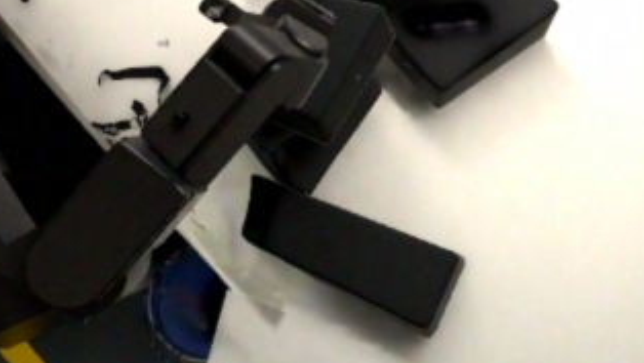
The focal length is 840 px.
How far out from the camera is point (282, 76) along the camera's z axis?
830 millimetres

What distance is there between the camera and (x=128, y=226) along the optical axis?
2.655ft

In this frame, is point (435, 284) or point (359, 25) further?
point (435, 284)

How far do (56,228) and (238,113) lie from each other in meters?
0.198

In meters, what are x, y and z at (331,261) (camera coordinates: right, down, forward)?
(0.014, 0.117, 1.229)

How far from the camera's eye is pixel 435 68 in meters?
1.246

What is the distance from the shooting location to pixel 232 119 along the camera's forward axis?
823 mm

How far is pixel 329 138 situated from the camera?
118.4 centimetres

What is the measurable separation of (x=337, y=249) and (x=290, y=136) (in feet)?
0.608

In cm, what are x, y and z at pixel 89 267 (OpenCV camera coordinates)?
(-21.5, 8.1, 81.4)

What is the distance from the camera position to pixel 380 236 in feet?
4.019

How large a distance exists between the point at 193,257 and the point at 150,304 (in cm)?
13.9

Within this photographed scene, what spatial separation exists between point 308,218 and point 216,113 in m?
0.443

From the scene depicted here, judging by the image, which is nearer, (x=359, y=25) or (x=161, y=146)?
(x=161, y=146)

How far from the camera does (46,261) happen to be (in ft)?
2.677

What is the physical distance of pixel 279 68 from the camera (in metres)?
0.820

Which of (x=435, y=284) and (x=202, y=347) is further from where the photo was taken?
(x=202, y=347)
